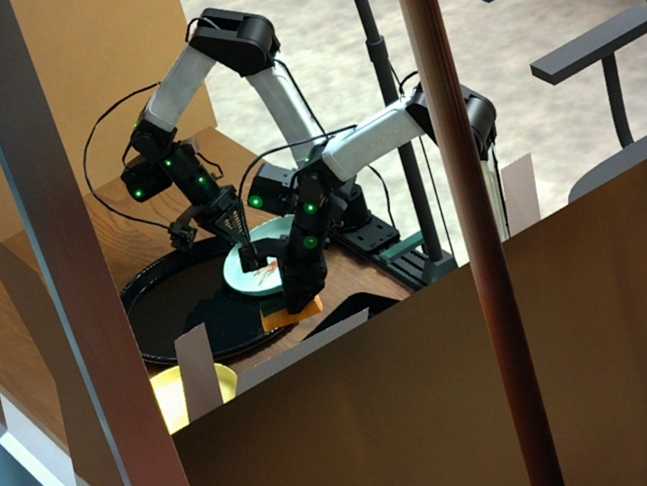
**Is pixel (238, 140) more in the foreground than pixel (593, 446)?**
no

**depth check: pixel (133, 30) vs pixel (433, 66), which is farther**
pixel (133, 30)

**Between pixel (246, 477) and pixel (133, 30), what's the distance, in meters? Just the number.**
1.7

